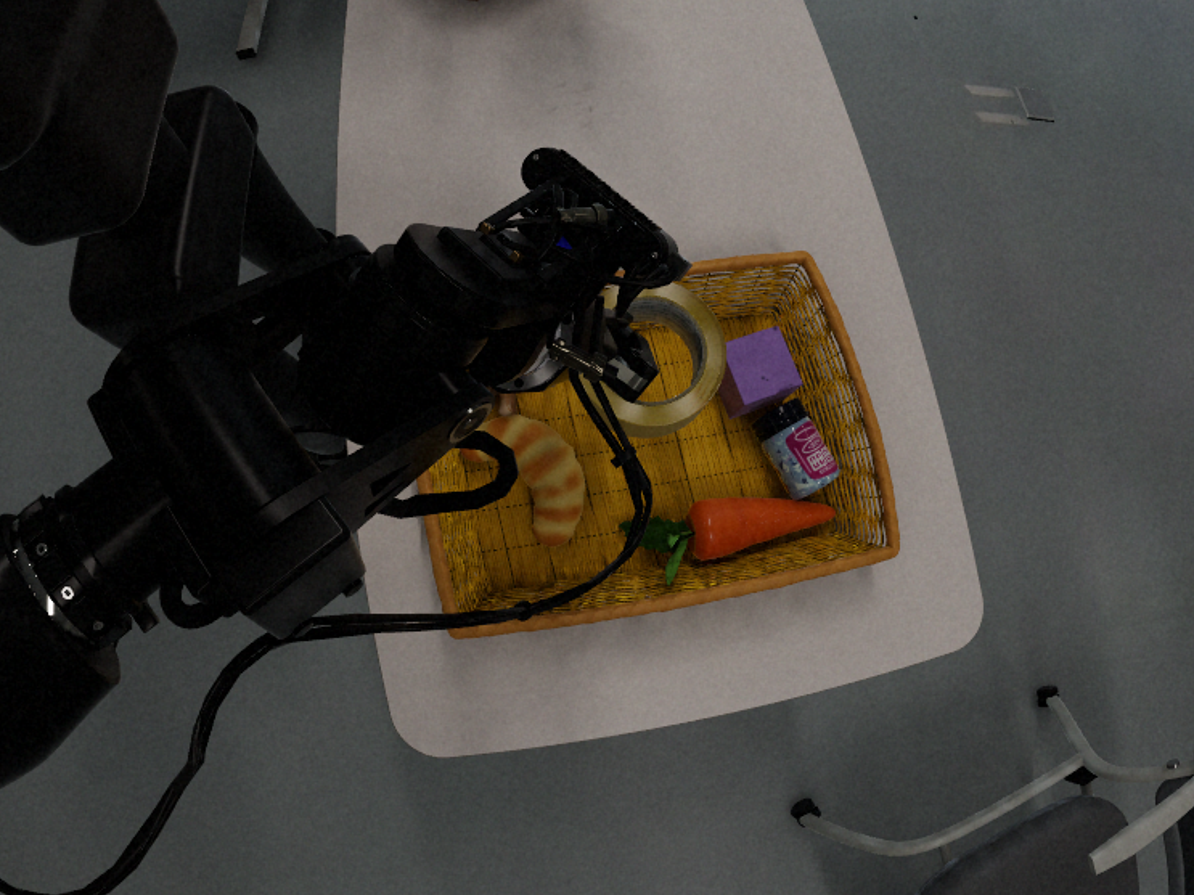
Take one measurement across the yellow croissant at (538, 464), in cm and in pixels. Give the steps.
True span: about 11.2 cm
Edges: (511, 414), (574, 530)
Apparent span = sqrt((574 - 511)^2 + (530 - 414)^2) = 132 px
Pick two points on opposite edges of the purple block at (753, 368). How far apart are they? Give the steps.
True span: about 6.9 cm
Edges: (742, 336), (767, 406)
Apparent span = sqrt((767 - 742)^2 + (406 - 336)^2) = 74 px
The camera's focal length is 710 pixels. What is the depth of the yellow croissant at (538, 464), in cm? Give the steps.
Distance from the camera = focal length * true span / apparent span = 710 * 11.2 / 132 = 60.2 cm
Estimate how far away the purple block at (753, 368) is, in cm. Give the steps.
Distance from the camera = focal length * true span / apparent span = 710 * 6.9 / 74 = 66.2 cm
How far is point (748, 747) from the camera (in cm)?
127.1
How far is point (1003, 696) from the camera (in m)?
1.384
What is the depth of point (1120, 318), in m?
1.728
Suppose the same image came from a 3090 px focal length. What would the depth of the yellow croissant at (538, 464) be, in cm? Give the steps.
Distance from the camera = focal length * true span / apparent span = 3090 * 11.2 / 132 = 262.2 cm
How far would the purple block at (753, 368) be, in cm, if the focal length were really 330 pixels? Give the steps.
Distance from the camera = focal length * true span / apparent span = 330 * 6.9 / 74 = 30.8 cm
